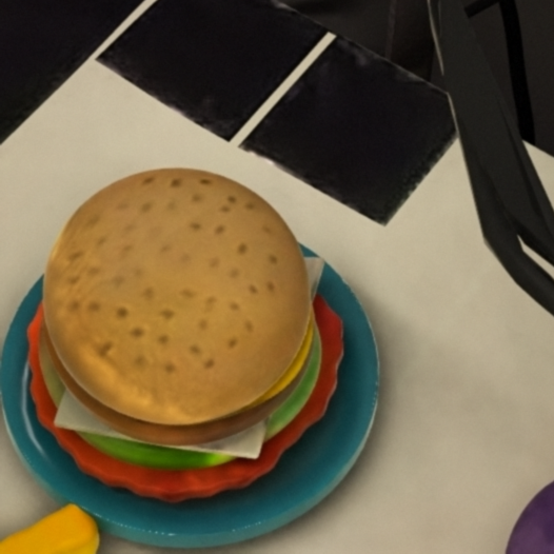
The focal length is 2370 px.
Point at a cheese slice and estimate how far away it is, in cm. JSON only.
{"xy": [295, 364], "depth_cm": 58.0}
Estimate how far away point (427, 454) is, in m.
0.63
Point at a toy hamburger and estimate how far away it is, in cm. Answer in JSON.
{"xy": [136, 322], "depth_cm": 56.4}
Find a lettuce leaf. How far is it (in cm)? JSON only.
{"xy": [162, 455], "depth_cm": 59.0}
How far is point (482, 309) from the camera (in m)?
0.65
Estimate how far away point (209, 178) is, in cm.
58.9
